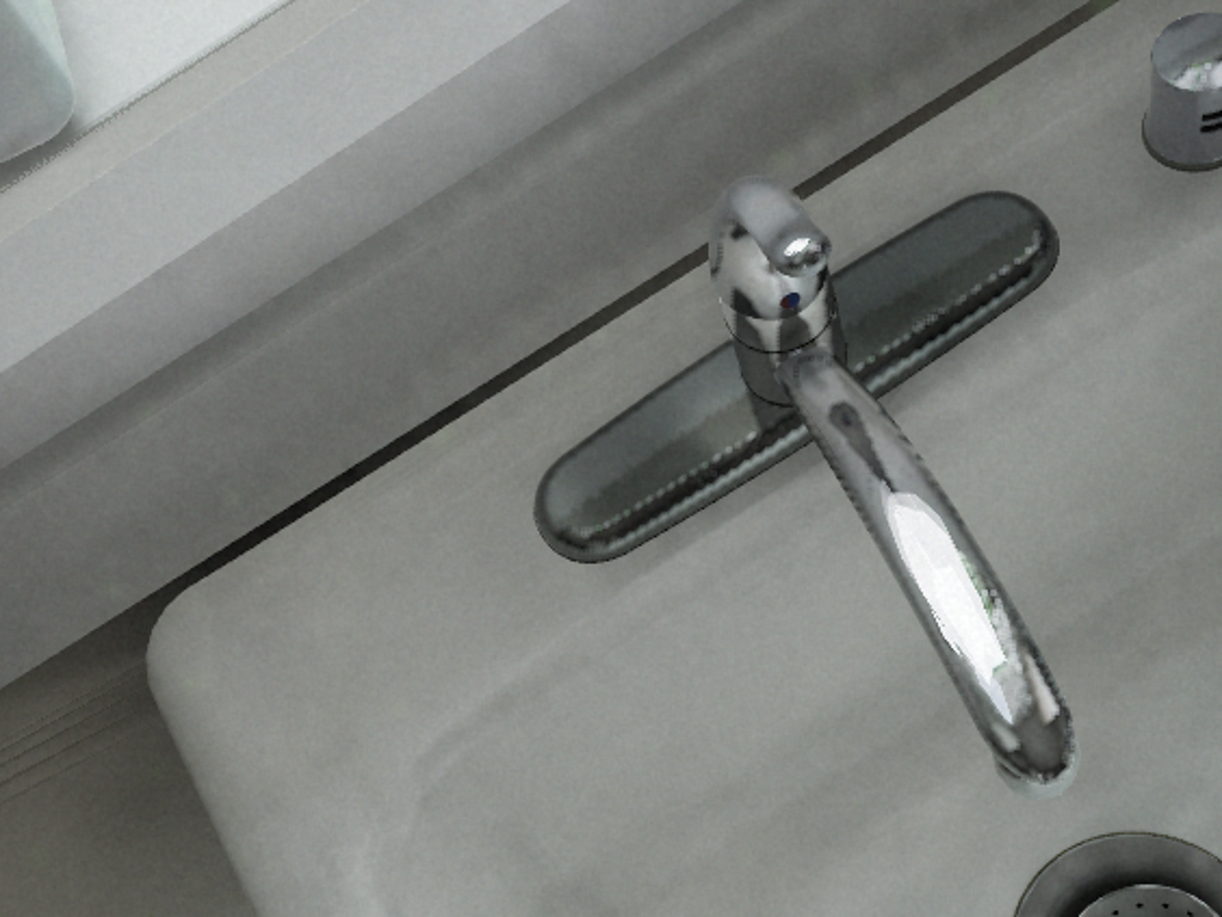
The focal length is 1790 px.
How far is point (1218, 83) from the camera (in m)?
0.72
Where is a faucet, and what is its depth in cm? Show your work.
Pixel: (644, 447)
Endpoints: (535, 520), (1030, 199)
Apparent span = sqrt((1030 - 535)**2 + (520 - 199)**2) = 590 px
Physical span ~ 25.1 cm
Distance = focal length * physical span / apparent span = 1790 * 25.1 / 590 = 76.2 cm
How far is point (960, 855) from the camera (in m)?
0.86
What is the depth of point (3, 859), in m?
0.79
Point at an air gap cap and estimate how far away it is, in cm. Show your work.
Pixel: (1210, 66)
Endpoints: (1196, 173), (1201, 13)
Apparent span = sqrt((1201 - 1196)**2 + (173 - 13)**2) = 160 px
Physical span ~ 6.7 cm
Distance = focal length * physical span / apparent span = 1790 * 6.7 / 160 = 75.0 cm
